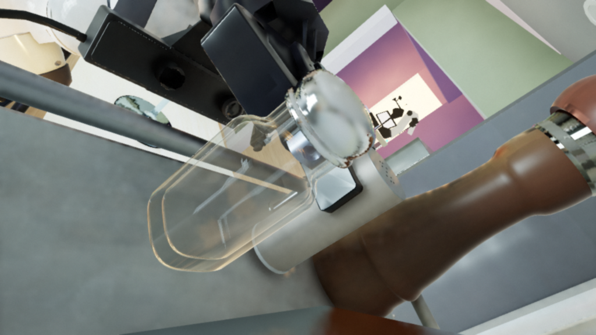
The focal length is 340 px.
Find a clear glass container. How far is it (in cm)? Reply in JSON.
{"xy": [217, 217], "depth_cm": 12.3}
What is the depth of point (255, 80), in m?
0.160
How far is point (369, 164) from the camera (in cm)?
15.8
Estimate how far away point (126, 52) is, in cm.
23.1
